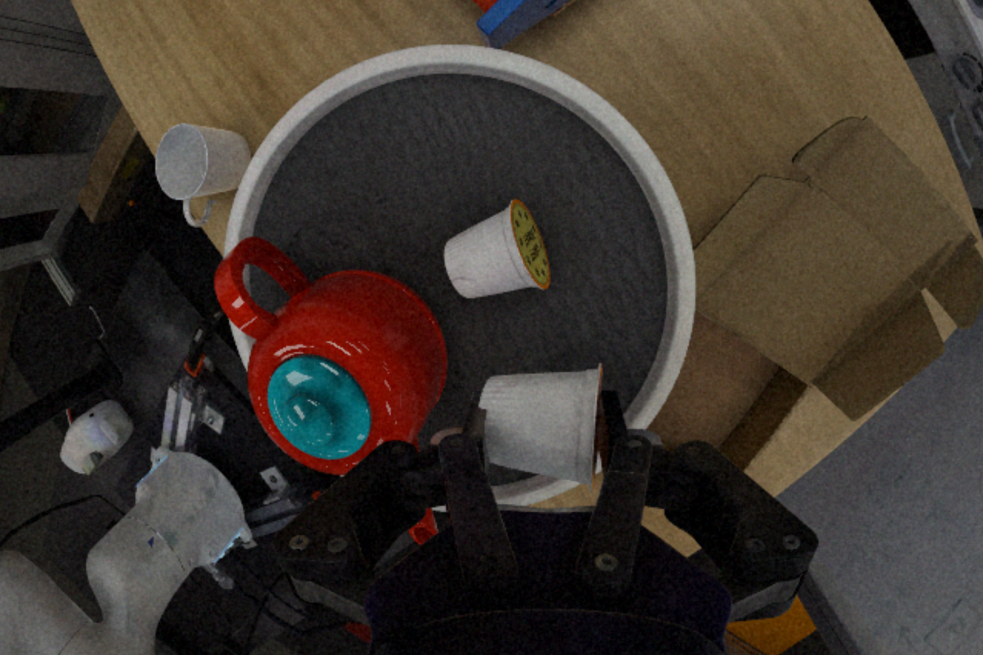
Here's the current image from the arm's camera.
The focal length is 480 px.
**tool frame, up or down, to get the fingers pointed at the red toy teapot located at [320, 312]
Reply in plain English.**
In the gripper's own frame, pointing straight at the red toy teapot located at [320, 312] requires the gripper to move up.

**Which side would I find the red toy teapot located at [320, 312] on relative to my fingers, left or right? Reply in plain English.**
Relative to the gripper, the red toy teapot located at [320, 312] is on the left.

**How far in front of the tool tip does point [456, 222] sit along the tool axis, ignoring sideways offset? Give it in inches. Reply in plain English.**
The approach-axis offset between the TCP and point [456, 222] is 4.0 in.

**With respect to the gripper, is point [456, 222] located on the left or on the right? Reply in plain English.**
From the hand's current position, point [456, 222] is to the left.

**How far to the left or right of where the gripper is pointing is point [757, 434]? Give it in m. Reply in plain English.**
The horizontal offset in the image from the tool tip to point [757, 434] is 0.227 m to the right.

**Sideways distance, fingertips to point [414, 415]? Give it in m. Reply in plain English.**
Compared with the fingertips, point [414, 415] sits off to the side by 0.064 m to the left.

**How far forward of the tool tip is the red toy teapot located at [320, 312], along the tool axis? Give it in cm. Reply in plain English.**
Moving straight along its axis, the tool tip reaches the level of the red toy teapot located at [320, 312] after 2.7 cm.

